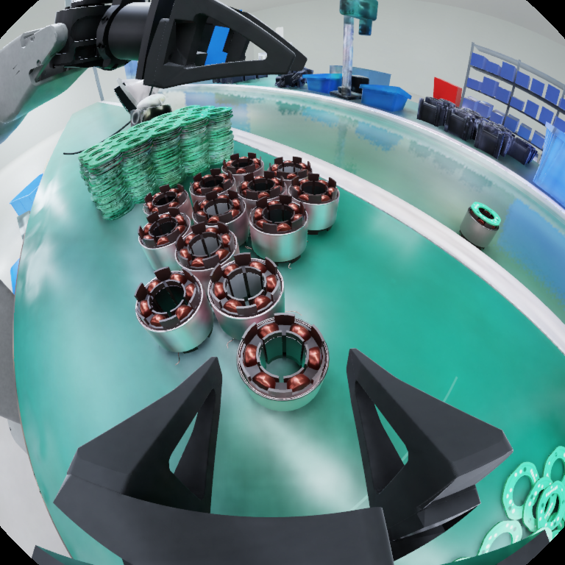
- Tell me the distance between the camera and the bare stator located at (x=168, y=304). Don't use digits.
- one hundred sixty millimetres
- Compute the norm of the vector from the copper wound silver stator located at (x=299, y=388) to the spot at (x=468, y=390). Don't use digits.
- one hundred twenty-three millimetres
- Find the depth of the copper wound silver stator located at (x=299, y=388). Don't use digits.
- one hundred ten millimetres
- What distance is the board panel located at (x=173, y=114) from the camera at? Don't use digits.
- two hundred ninety-seven millimetres
- Depth-wise, which is further back, the spot at (x=406, y=204) or the spot at (x=65, y=427)?
- the spot at (x=406, y=204)
